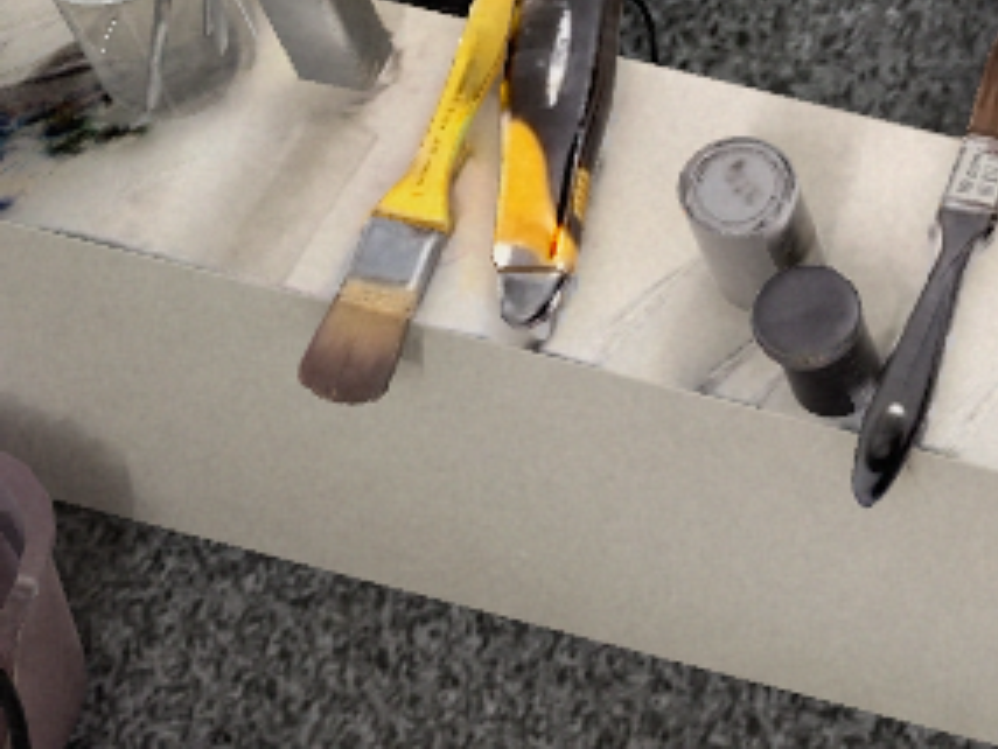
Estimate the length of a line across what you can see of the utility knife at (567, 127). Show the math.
Physical size ~ 3.7 cm
Endpoints: (500, 116), (605, 134)
Size in pixels = sqrt((605 - 500)**2 + (134 - 116)**2) = 107 px
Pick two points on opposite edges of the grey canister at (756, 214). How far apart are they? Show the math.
Physical size ~ 4.1 cm
Endpoints: (695, 241), (805, 194)
Size in pixels = sqrt((805 - 695)**2 + (241 - 194)**2) = 120 px
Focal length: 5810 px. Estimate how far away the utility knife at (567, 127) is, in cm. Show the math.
Depth = focal length * physical size / size in pixels = 5810 * 3.7 / 107 = 200.9 cm
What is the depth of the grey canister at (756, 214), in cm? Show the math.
Depth = focal length * physical size / size in pixels = 5810 * 4.1 / 120 = 198.5 cm
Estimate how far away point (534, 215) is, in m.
2.019
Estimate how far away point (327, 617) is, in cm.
223.9
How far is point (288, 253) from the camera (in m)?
2.047
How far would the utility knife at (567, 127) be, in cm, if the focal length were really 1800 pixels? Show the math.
Depth = focal length * physical size / size in pixels = 1800 * 3.7 / 107 = 62.2 cm
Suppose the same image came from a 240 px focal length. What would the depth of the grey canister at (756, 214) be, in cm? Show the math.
Depth = focal length * physical size / size in pixels = 240 * 4.1 / 120 = 8.2 cm
